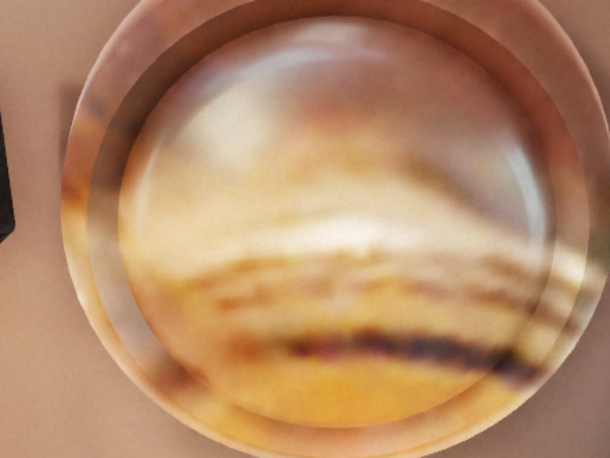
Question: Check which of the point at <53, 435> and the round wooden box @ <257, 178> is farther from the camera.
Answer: the point at <53, 435>

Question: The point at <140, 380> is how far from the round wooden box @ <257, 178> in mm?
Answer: 31 millimetres

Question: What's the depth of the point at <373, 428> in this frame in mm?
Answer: 84 millimetres

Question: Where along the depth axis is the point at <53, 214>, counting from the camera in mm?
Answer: 117 millimetres

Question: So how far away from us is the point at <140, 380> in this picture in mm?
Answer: 83 millimetres

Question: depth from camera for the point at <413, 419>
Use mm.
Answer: 83 millimetres

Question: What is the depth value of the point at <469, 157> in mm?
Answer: 68 millimetres

